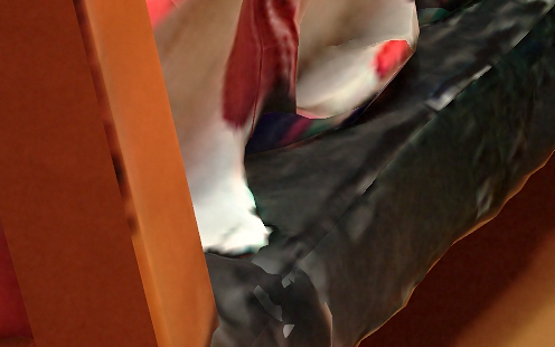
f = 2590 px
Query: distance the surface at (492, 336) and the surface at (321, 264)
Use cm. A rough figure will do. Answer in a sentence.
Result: I'd say 21 cm.
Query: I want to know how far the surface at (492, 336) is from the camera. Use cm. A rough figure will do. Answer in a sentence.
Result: The surface at (492, 336) sits about 127 cm away.
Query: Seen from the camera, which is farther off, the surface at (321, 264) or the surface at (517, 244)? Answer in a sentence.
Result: The surface at (517, 244) is farther.
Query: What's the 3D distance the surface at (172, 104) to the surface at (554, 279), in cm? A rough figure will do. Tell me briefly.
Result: Roughly 30 cm in a straight line.
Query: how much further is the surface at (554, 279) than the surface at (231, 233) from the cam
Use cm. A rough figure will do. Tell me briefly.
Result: Around 23 cm deeper.
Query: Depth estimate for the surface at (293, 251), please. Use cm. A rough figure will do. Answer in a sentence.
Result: It's roughly 107 cm from the lens.
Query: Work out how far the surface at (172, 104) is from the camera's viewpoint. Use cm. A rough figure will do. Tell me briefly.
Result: Close to 109 cm.
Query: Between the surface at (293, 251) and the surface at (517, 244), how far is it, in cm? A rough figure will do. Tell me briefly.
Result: approx 29 cm
